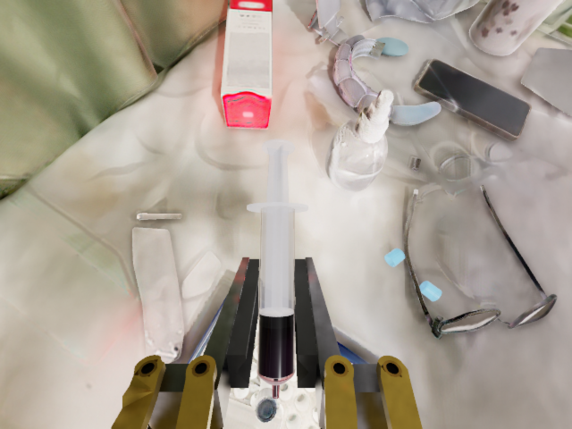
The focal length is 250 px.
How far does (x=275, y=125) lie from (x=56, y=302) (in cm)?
30.2

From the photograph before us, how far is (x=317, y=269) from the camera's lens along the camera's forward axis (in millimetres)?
265

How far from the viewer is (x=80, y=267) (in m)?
0.247

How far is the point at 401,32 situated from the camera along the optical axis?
41.9 centimetres

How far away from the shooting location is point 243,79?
284mm

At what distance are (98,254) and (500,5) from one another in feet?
2.078

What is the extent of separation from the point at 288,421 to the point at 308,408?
2.4cm

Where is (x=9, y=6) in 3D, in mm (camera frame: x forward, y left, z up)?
(219, 245, 184)

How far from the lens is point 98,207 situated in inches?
10.64

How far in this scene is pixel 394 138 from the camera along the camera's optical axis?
1.103ft

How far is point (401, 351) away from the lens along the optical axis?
0.242m

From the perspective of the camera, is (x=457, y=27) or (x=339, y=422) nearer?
(x=339, y=422)

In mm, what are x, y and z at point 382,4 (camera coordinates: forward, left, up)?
(416, -162, 355)

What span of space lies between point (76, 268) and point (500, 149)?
536mm

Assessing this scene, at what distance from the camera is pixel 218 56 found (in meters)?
0.365

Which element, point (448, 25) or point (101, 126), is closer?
point (101, 126)

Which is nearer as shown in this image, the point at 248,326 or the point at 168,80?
the point at 248,326

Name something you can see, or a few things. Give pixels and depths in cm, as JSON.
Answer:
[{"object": "syringe", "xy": [273, 231], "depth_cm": 14.1}, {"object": "black phone", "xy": [437, 81], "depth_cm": 36.9}, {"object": "clear bottle", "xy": [362, 160], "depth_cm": 25.0}]
